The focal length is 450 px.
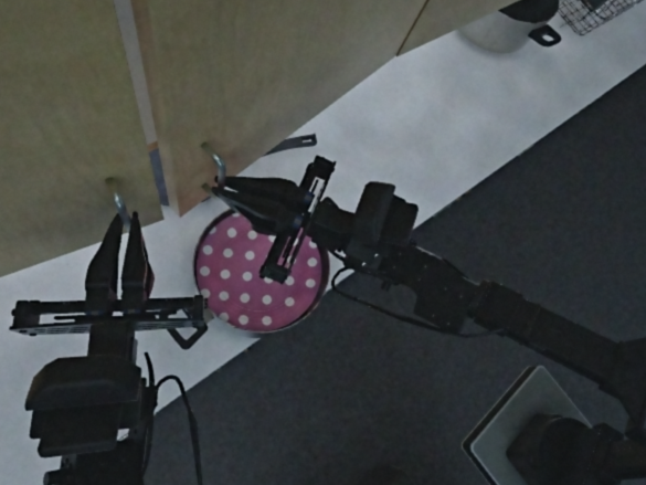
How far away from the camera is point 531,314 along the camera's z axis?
0.457 metres

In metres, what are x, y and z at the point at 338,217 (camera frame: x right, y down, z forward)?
(0.017, -0.027, 0.481)

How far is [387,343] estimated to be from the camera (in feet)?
6.040

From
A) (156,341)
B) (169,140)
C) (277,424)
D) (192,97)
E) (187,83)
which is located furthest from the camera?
(277,424)

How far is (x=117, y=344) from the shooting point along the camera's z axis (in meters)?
0.393

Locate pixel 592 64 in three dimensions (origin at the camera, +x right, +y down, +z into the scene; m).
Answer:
(0.874, -0.576, 1.369)

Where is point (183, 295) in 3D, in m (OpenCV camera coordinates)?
(-0.258, 0.097, 0.883)

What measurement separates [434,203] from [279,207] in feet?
2.194

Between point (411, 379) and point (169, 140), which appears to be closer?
point (169, 140)

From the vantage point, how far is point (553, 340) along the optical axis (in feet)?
1.441

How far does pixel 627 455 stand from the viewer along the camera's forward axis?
21.51 inches

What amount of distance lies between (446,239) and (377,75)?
1.082m

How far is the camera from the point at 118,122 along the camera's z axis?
0.357 m

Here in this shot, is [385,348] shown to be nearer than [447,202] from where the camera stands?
No

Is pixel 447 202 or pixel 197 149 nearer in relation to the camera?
pixel 197 149

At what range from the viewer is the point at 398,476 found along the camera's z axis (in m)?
1.506

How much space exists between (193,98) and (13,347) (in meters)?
0.647

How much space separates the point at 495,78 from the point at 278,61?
1.013 m

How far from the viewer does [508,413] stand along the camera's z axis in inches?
30.02

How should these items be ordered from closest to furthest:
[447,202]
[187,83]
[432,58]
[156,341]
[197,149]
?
[187,83] < [197,149] < [156,341] < [447,202] < [432,58]

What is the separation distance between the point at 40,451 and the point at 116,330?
0.346ft

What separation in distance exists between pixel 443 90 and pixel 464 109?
0.079 m

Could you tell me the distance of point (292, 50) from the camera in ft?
1.448
